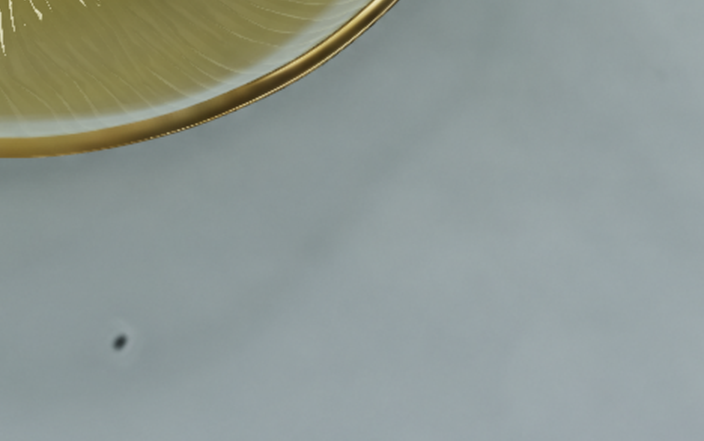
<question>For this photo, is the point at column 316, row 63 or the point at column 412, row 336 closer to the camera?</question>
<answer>the point at column 316, row 63</answer>
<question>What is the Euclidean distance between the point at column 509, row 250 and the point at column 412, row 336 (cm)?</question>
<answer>2.8 cm</answer>
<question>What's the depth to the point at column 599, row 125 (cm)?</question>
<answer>21.9 cm</answer>
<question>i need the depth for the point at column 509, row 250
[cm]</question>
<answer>21.1 cm</answer>
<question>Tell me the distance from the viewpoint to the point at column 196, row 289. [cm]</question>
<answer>20.2 cm</answer>
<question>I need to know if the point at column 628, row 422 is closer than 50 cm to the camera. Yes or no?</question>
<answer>yes</answer>
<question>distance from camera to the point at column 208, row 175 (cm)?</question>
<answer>20.7 cm</answer>
